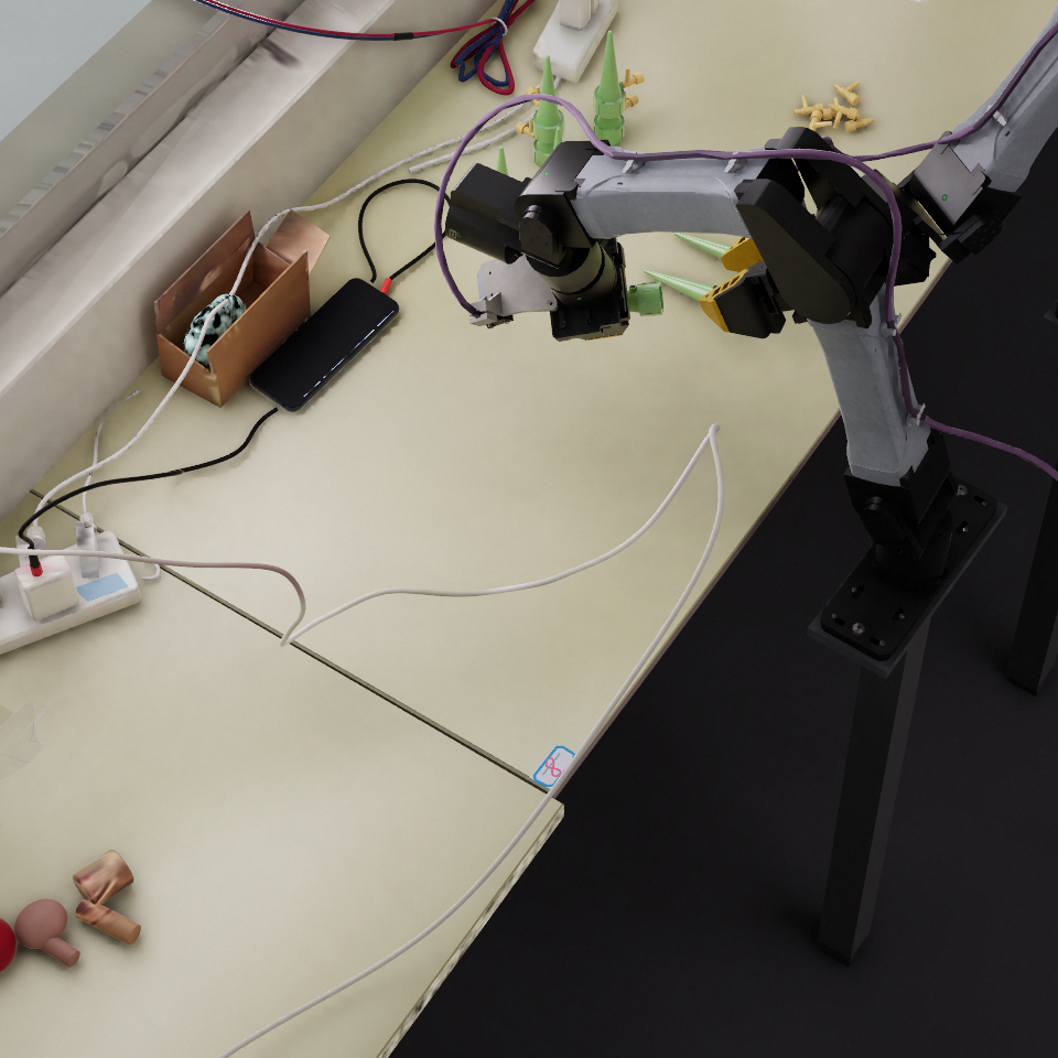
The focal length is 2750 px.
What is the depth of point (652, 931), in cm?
303.6
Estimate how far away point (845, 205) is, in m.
2.13
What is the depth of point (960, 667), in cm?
324.2
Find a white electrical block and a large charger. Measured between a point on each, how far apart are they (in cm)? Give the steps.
White electrical block: at (552, 43), depth ≈ 275.1 cm
Large charger: at (53, 576), depth ≈ 231.0 cm
Gap in the image plane ≈ 66.1 cm
Depth gap = 275.1 − 231.0 = 44.1 cm
Total distance = √(gap in the image plane² + depth gap²) = √(66.1² + 44.1²) = 79.5 cm
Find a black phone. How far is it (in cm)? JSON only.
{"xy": [306, 356], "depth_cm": 253.2}
